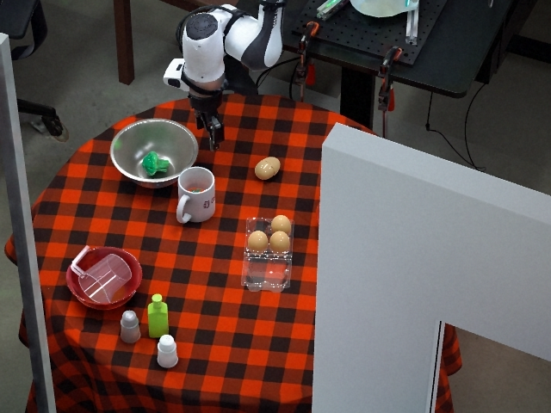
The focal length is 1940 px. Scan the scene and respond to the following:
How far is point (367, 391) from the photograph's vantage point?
2.706 m

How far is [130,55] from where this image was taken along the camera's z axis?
5.640 metres

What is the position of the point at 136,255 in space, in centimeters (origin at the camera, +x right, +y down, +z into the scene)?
(-30.8, 10.8, 430.2)

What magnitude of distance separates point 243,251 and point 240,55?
1.463 feet

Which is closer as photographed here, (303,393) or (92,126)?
(303,393)

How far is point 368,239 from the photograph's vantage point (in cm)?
247.6

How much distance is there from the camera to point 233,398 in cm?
404.1

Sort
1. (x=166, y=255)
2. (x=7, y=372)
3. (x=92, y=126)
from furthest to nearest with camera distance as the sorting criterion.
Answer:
(x=92, y=126), (x=7, y=372), (x=166, y=255)

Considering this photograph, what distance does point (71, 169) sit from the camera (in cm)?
447.3

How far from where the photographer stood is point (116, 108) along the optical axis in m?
5.645

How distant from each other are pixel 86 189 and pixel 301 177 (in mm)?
493

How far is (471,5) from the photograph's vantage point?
4.672m

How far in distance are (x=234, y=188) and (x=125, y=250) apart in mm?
340

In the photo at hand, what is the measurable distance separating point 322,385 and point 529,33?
3.305 m

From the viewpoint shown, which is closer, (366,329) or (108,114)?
(366,329)

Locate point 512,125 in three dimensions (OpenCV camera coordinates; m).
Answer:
(0.685, -0.235, 5.616)

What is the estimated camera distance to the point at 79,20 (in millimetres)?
5897
